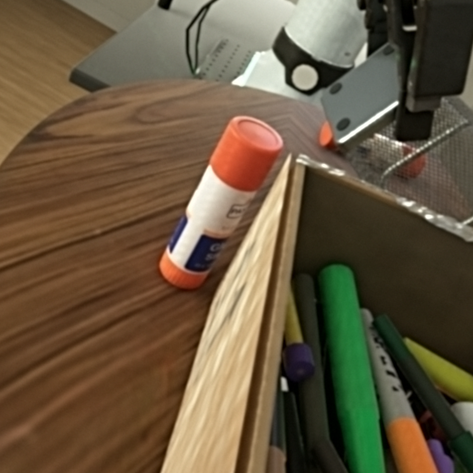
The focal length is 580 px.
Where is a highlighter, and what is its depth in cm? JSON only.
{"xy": [364, 432], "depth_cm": 21.3}
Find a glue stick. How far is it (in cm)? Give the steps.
Position in the image: (198, 246)
Opposite edges: (181, 219), (225, 243)
Apparent size = sqrt((225 - 181)^2 + (243 - 219)^2) = 50 px
True size: about 2.6 cm
Distance from the camera = focal length * true size / apparent size = 580 * 2.6 / 50 = 30.2 cm
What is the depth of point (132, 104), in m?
0.441
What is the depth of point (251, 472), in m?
0.133
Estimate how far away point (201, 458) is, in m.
0.169
